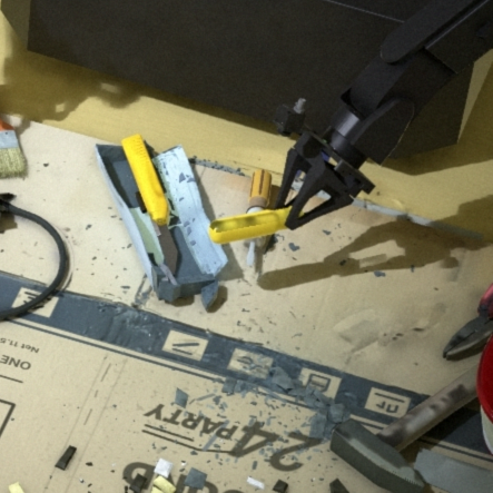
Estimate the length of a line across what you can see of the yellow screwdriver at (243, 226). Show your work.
Actual size ≈ 9.2 cm
Opposite edges: (209, 233), (285, 218)
Size in the image = √((285 − 209)² + (233 − 218)²) = 77 px
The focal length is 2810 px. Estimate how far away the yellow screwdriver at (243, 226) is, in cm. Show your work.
Depth = focal length × actual size / size in the image = 2810 × 9.2 / 77 = 335.7 cm
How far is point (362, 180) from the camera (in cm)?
318.1
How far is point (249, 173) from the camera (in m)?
3.438
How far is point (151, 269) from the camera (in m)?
3.230
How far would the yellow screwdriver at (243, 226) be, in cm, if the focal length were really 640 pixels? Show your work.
Depth = focal length × actual size / size in the image = 640 × 9.2 / 77 = 76.5 cm
